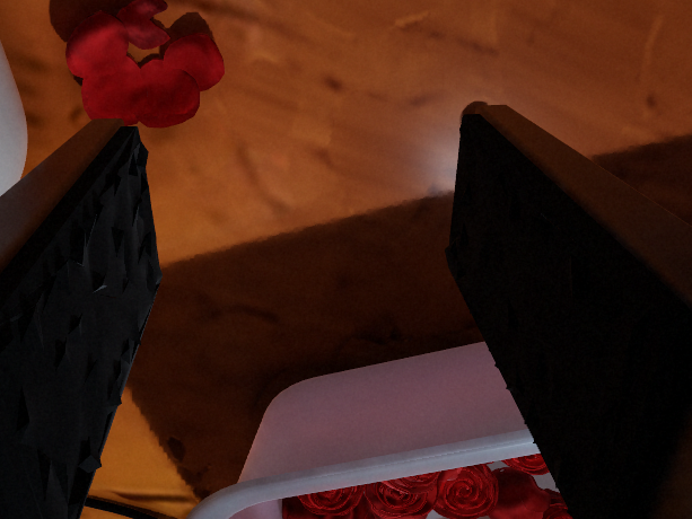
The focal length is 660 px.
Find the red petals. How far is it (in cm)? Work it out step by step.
Position in the image: (158, 102)
Opposite edges: (81, 89), (212, 39)
Size in the image = sqrt((212 - 81)^2 + (89 - 39)^2) = 140 px
Physical size ≈ 3.9 cm
Depth = focal length * physical size / size in the image = 660 * 3.9 / 140 = 18.4 cm
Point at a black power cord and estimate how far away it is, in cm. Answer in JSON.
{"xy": [103, 503], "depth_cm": 33.0}
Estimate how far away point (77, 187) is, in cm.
6.3
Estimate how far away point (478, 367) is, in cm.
25.3
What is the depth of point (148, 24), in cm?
17.7
